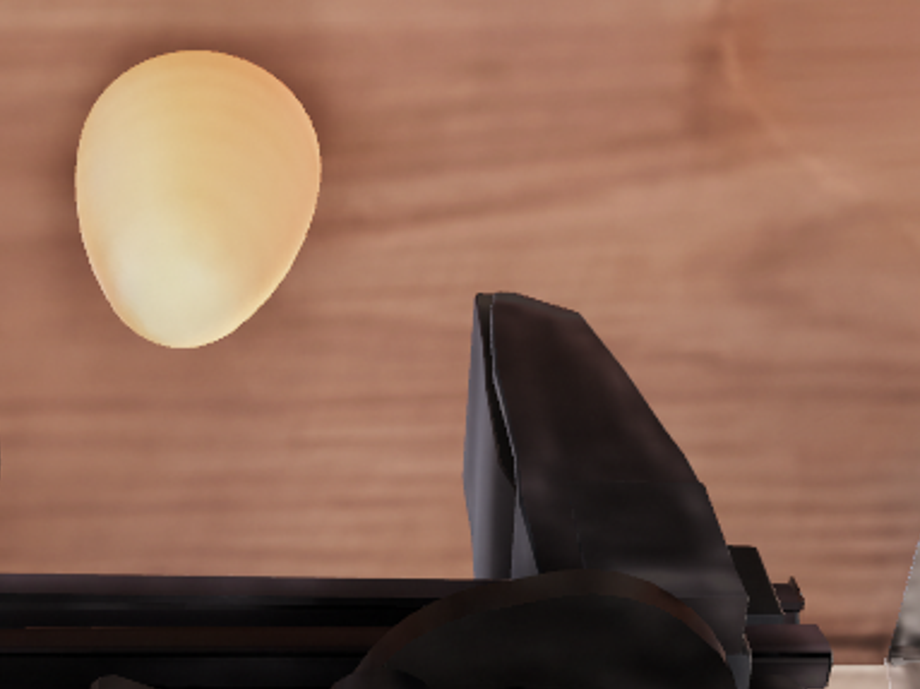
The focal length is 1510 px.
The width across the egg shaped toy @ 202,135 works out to 32 mm.
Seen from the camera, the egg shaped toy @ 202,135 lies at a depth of 191 mm.
